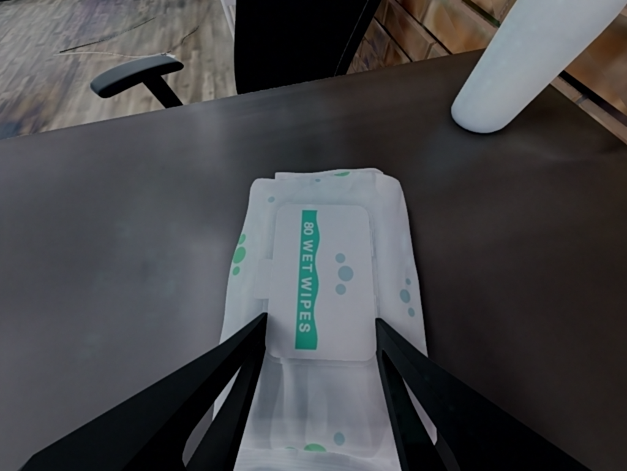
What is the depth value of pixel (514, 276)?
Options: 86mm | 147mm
147mm
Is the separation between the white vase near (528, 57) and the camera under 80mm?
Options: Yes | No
No
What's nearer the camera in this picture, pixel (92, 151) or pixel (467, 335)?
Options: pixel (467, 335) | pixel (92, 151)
pixel (467, 335)
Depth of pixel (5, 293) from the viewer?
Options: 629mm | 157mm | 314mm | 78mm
157mm
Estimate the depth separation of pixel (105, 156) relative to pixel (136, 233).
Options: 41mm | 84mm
41mm
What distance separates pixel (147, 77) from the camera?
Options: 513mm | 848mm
513mm
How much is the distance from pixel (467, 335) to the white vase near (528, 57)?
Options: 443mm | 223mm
223mm
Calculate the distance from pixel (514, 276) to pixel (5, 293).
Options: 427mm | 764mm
427mm
